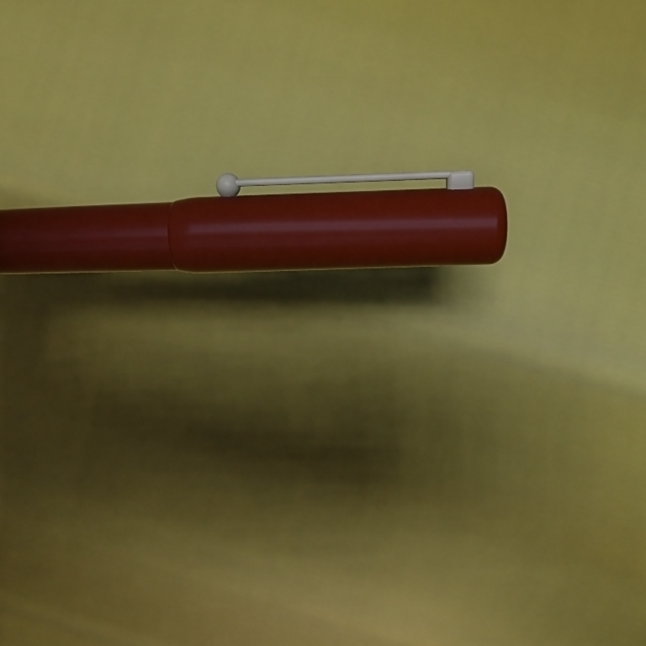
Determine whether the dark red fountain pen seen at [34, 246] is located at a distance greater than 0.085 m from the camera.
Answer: Yes
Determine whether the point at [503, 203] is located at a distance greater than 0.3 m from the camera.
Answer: No
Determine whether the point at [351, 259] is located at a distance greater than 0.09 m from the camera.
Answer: Yes
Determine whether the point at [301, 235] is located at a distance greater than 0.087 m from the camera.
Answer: Yes
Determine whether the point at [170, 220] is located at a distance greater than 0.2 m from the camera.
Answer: No
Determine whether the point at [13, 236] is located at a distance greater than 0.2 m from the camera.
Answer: No
